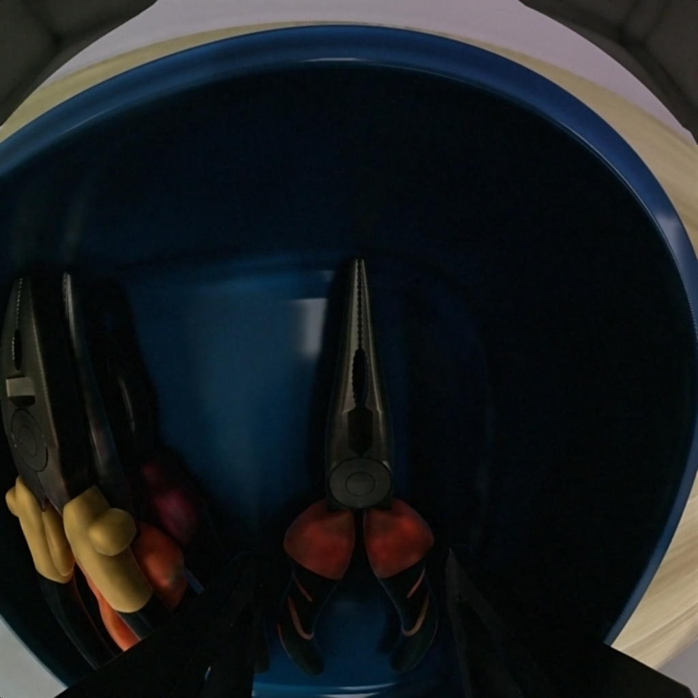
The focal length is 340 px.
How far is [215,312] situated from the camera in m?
0.08

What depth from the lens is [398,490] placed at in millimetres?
91

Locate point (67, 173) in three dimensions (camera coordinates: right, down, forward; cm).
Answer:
(-3.6, -2.2, 2.9)

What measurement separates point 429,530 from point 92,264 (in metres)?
0.11

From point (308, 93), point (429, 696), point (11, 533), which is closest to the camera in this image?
point (308, 93)

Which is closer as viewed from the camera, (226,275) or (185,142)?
(185,142)

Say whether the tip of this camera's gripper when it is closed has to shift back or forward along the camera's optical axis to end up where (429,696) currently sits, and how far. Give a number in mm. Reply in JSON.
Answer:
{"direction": "forward", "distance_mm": 19}

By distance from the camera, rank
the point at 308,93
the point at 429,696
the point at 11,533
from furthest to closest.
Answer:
the point at 429,696 → the point at 11,533 → the point at 308,93

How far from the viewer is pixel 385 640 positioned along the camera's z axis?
0.10 meters

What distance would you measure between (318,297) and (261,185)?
1.58 inches

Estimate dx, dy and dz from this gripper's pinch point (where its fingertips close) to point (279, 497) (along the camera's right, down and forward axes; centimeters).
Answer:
(-2.1, -1.9, 0.8)

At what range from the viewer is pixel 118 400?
0.07 metres

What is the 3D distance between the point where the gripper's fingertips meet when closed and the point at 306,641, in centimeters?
4.2

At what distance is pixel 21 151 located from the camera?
0.02m

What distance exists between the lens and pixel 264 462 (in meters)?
0.09

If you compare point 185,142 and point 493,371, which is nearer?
point 185,142

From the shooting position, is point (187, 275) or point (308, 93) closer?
point (308, 93)

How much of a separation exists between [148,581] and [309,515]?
0.05m

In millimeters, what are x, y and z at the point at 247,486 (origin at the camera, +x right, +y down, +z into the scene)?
(-30, 40, 91)

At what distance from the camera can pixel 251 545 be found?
94mm

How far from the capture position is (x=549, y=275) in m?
0.05

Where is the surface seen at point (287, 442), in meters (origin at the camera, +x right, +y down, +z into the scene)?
(-0.017, 0.025, 0.088)

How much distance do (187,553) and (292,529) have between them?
0.03m

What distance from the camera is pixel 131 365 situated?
0.08 meters

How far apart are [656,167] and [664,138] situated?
2.0 cm

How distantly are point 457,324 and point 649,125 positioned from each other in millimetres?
124

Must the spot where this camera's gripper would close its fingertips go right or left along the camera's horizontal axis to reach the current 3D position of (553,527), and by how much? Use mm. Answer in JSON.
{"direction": "right", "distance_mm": 45}
